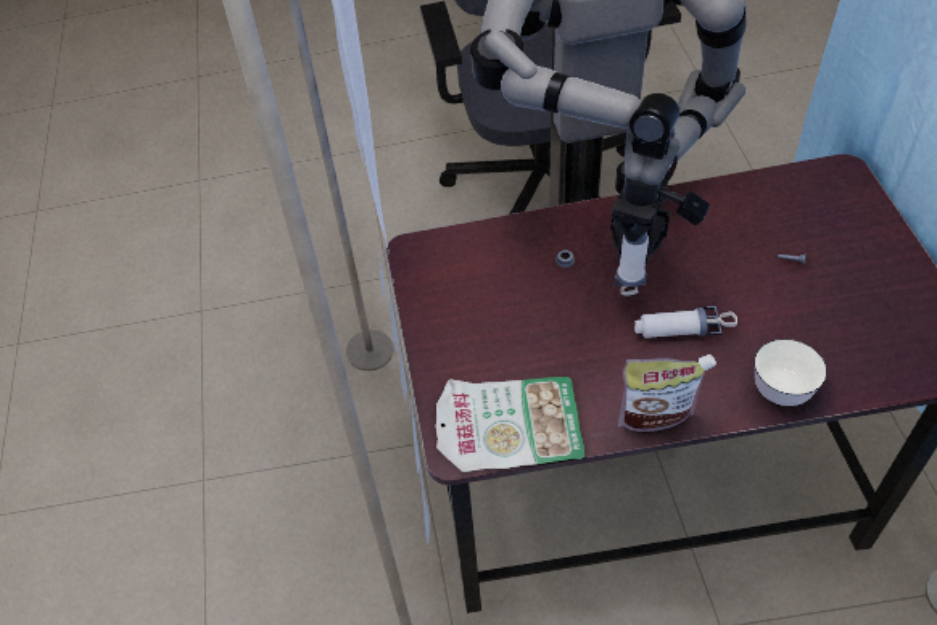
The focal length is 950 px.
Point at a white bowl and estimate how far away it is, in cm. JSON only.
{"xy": [783, 363], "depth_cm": 172.7}
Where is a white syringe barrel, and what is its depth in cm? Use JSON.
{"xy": [635, 256], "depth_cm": 170.1}
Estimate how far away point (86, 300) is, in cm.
311.7
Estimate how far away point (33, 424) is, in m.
2.832
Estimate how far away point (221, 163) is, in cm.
344.1
